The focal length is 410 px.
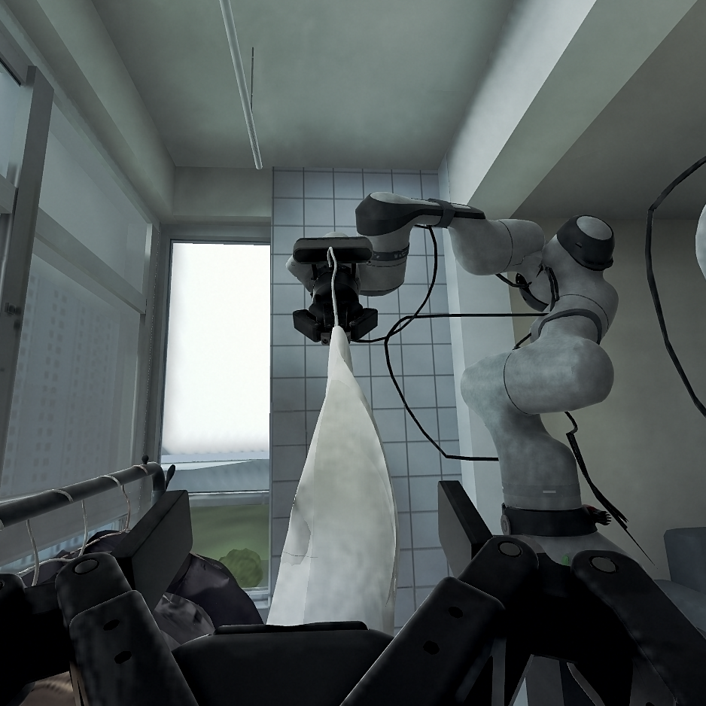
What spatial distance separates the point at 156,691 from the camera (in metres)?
0.060

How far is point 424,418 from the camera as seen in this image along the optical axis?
1.912 meters

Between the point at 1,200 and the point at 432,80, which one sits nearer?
the point at 1,200

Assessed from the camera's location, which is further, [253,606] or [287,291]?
[287,291]

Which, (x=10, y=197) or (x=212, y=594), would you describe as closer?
(x=212, y=594)

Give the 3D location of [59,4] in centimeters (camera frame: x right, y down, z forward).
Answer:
(-80.3, -95.2, 112.8)

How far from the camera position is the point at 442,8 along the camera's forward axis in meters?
1.365

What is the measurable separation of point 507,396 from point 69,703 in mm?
619

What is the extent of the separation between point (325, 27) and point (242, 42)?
0.296m

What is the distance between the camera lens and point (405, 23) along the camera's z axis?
4.624ft

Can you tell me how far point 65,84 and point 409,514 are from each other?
1.994 metres

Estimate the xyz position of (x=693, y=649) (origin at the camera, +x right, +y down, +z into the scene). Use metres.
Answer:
(0.057, 0.049, 0.069)

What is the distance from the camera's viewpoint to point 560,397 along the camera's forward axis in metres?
0.591

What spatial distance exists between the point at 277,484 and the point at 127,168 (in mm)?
1448

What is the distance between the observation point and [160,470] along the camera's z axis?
30.62 inches

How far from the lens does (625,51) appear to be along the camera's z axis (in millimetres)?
1096

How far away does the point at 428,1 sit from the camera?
1340mm
